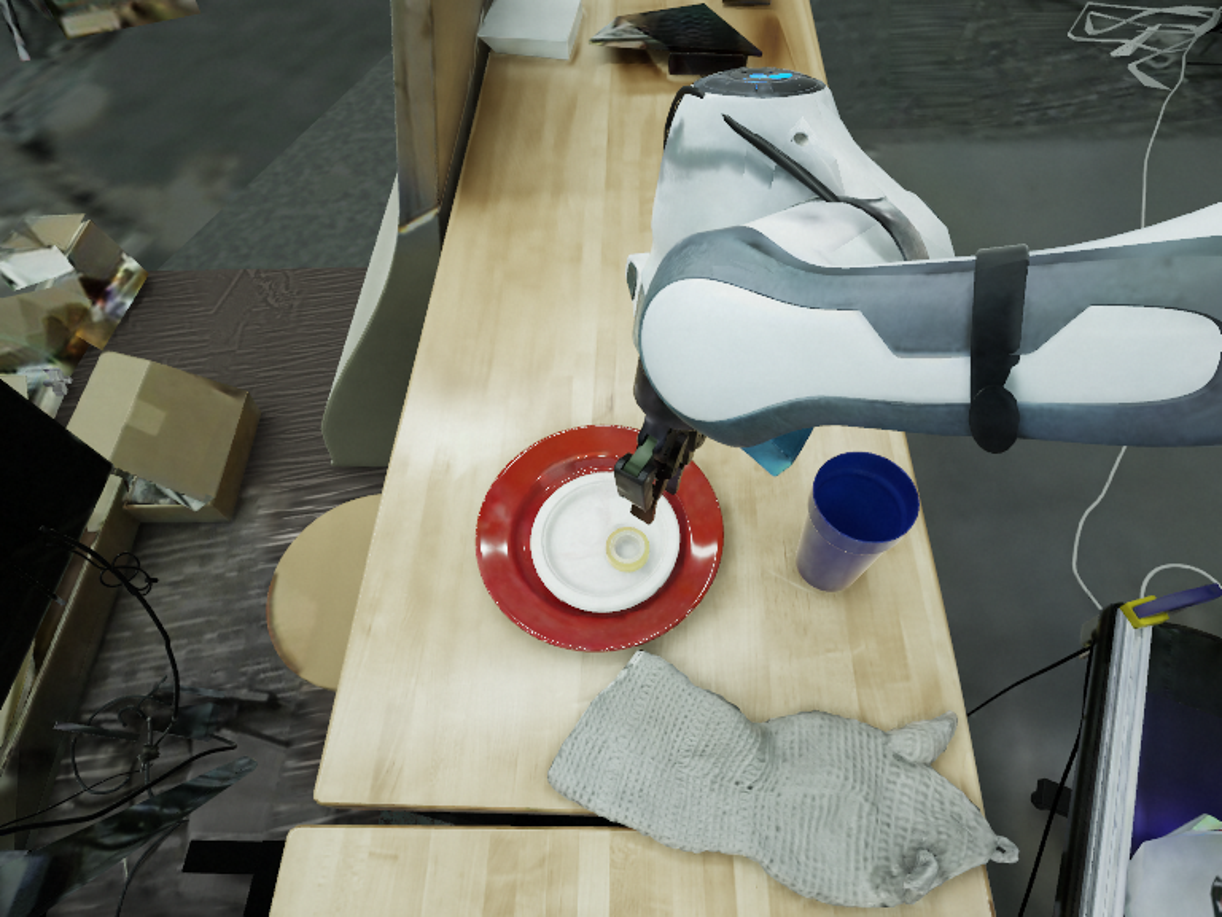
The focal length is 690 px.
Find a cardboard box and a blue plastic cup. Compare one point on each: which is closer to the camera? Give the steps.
Cardboard box: pixel (126, 414), depth ≈ 167.8 cm
Blue plastic cup: pixel (856, 508), depth ≈ 67.1 cm
Depths: 67.1 < 167.8
Closer to the camera: blue plastic cup
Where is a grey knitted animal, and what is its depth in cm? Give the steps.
Location: (802, 779)
Edge pixels: (562, 743), (989, 827)
Apparent span = sqrt((989 - 562)^2 + (827 - 743)^2) = 435 px
True span ≈ 36.8 cm
Depth = focal length * true span / apparent span = 690 * 36.8 / 435 = 58.4 cm
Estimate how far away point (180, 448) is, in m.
1.722
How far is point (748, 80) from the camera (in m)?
0.349
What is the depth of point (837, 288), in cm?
25.6
